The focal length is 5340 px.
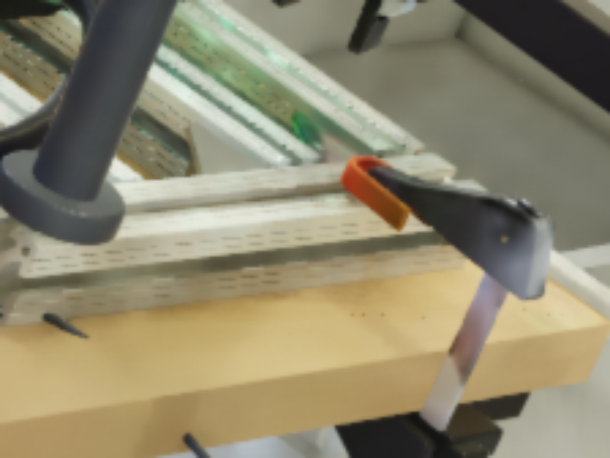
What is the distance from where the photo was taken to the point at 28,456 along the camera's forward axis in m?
2.054

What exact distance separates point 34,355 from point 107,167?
0.265 feet

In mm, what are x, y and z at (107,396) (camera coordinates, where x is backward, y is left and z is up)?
(-2085, 77, -65)

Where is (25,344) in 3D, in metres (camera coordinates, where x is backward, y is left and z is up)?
(-2.098, 0.110, -0.045)

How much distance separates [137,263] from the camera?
214.8 cm

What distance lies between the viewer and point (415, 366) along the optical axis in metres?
2.247

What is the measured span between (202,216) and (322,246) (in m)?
0.102

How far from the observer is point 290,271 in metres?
2.240

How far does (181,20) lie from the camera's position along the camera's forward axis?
2.382 metres

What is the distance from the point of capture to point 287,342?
7.220ft

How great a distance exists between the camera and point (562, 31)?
6.403 ft

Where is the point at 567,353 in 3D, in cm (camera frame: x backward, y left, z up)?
(-234.4, -11.5, -5.4)

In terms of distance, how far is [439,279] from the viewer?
7.633 ft

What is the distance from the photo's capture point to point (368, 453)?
2281 millimetres

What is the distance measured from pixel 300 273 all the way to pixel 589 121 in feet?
2.610
